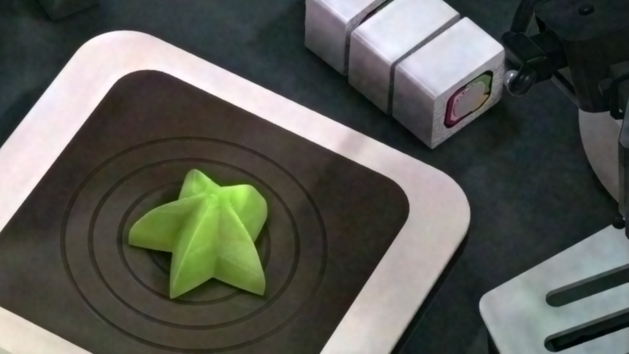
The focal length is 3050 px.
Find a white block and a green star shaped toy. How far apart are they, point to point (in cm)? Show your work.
White block: pixel (470, 84), depth ≈ 108.2 cm
Green star shaped toy: pixel (220, 237), depth ≈ 100.3 cm
Offset in the image plane ≈ 10.2 cm
Depth offset = 108.2 - 100.3 = 7.9 cm
Total distance = √(offset in the image plane² + depth offset²) = √(10.2² + 7.9²) = 12.9 cm
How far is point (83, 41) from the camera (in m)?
1.12
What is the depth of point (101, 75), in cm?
106.6
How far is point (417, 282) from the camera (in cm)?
101.5
